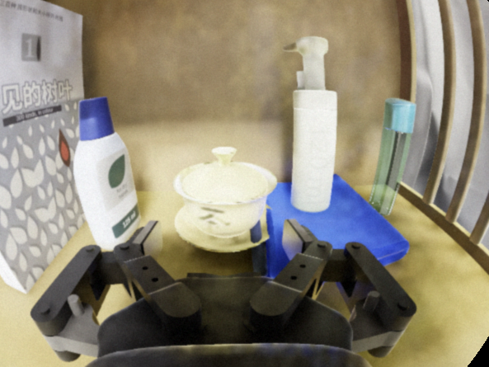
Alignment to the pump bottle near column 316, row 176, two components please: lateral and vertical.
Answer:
9.4 cm to the right / 2.7 cm up
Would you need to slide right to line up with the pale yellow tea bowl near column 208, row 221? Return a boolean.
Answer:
False
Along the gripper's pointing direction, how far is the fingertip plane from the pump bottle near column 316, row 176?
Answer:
Roughly 5.7 cm
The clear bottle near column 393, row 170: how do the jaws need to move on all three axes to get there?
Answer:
19.2 cm to the right / 3.6 cm up / 4.6 cm forward
